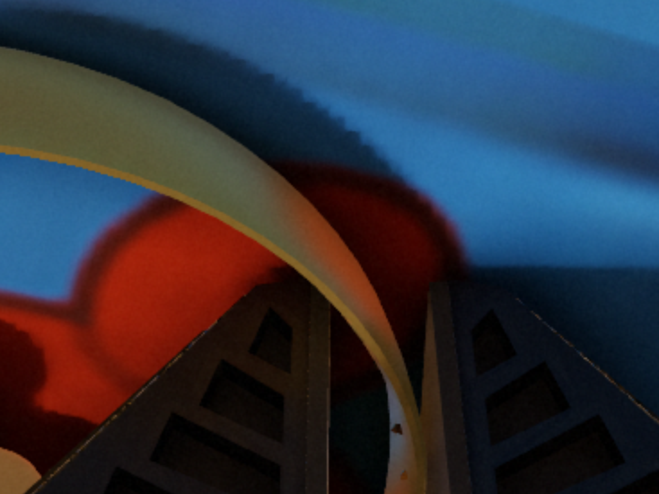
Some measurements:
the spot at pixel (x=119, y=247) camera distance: 9 cm
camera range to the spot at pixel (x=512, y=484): 8 cm
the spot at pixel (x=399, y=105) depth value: 9 cm
